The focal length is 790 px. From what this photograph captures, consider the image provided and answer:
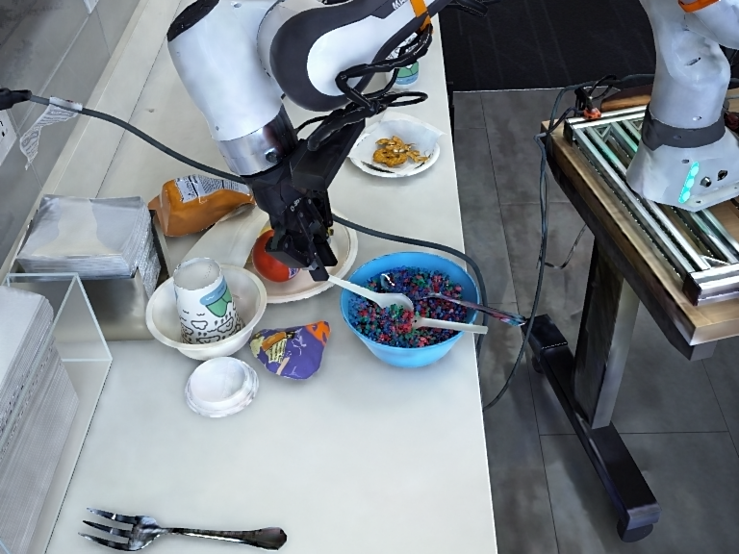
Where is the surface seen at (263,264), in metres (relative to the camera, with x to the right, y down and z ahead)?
(-0.146, -0.017, 1.083)

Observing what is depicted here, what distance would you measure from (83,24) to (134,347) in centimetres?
59.9

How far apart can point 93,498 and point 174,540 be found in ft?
0.373

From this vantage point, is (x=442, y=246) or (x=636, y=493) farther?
(x=636, y=493)

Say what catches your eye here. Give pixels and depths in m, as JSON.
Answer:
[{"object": "dark grey tube", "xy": [482, 287], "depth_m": 1.184}, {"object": "silver fork", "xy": [141, 540], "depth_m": 0.837}, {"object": "white plastic spoon", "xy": [388, 298], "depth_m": 1.010}, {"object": "purple packet", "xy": [273, 344], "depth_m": 0.991}]

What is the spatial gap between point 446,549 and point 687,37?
2.800 ft

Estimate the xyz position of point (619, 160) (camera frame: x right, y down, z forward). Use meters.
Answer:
(0.459, -0.215, 1.449)

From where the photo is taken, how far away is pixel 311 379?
993 mm

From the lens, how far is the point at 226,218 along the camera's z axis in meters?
1.195

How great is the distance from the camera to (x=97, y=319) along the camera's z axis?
1.030 metres

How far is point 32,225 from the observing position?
1065 millimetres

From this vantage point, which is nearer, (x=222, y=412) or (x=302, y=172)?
(x=302, y=172)

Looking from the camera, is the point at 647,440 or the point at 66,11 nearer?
the point at 66,11

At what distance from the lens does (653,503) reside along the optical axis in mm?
1603

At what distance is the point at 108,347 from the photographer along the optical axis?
3.444ft

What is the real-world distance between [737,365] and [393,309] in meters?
1.433

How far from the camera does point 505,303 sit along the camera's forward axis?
2284mm

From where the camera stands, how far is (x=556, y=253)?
243.0cm
